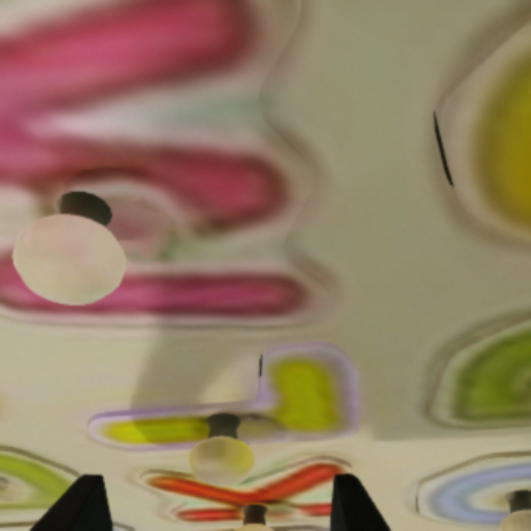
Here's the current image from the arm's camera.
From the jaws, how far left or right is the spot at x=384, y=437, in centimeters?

2.7 cm right

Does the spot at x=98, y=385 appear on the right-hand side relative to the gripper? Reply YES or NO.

NO

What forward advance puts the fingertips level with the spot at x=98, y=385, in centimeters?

0.7 cm

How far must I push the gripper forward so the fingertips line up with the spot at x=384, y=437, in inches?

0.5 in

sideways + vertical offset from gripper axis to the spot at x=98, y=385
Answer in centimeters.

1.8 cm left, then 1.7 cm up

